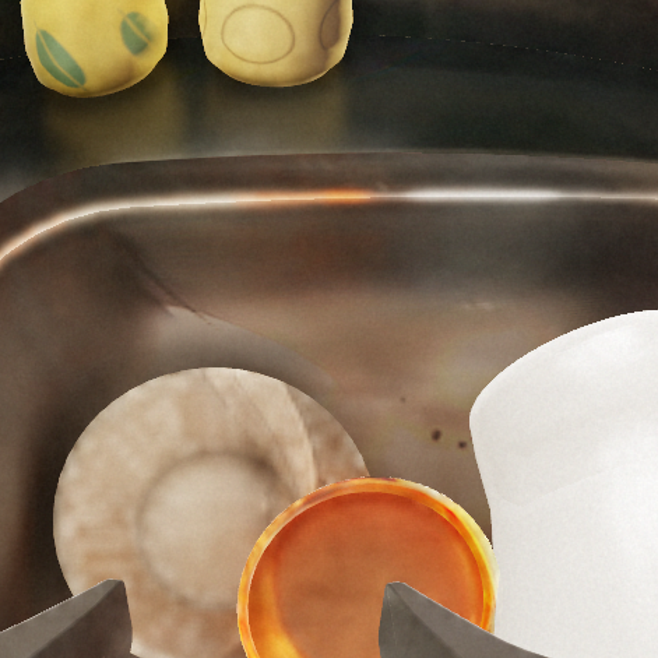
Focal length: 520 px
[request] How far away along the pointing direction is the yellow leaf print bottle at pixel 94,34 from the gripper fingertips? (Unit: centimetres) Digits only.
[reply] 8.7
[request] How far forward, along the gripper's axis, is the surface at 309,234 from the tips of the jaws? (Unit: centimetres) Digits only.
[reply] 11.8
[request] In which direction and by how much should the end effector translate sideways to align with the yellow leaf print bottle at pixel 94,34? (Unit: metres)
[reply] 0.055 left
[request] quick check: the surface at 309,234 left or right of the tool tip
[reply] right
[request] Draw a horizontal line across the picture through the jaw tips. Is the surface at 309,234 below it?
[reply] no
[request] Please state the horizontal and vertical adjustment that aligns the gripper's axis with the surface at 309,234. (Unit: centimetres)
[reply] 1.8 right, then 6.4 up
